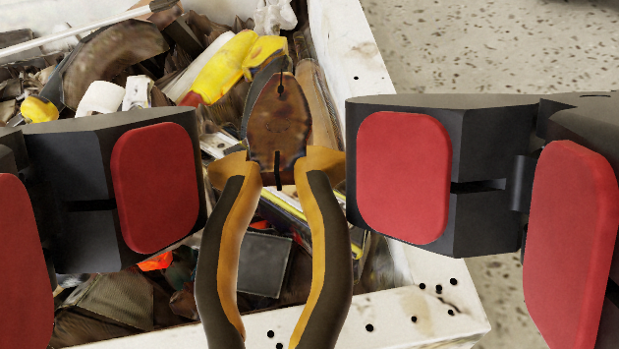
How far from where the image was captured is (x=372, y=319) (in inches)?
7.93

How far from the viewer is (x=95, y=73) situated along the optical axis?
30.5 centimetres

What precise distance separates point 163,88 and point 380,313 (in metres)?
0.234

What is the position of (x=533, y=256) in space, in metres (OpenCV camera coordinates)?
(0.042, 0.016, 0.091)

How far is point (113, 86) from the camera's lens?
0.730 feet

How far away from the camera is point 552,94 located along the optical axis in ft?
0.387

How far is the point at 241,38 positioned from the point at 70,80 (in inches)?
4.78

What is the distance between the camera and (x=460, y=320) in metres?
0.201

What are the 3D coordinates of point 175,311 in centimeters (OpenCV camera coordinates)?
(-7.9, 8.0, 26.4)

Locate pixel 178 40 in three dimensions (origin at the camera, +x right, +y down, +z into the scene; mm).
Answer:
(-98, -98, 351)

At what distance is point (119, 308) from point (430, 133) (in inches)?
7.75

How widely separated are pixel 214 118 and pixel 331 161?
0.190 metres

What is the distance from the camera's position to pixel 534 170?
11.5cm

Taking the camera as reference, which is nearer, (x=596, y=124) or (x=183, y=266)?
(x=596, y=124)

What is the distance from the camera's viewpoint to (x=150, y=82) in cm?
30.1

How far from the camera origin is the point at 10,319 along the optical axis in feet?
0.230

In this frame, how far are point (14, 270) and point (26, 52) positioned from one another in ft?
1.201

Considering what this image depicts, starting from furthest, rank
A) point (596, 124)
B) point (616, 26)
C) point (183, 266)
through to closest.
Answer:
point (616, 26)
point (183, 266)
point (596, 124)

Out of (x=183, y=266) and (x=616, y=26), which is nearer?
(x=183, y=266)

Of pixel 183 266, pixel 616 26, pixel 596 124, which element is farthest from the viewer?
pixel 616 26

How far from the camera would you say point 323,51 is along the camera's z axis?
34.3 centimetres

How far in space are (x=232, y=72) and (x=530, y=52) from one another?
255mm
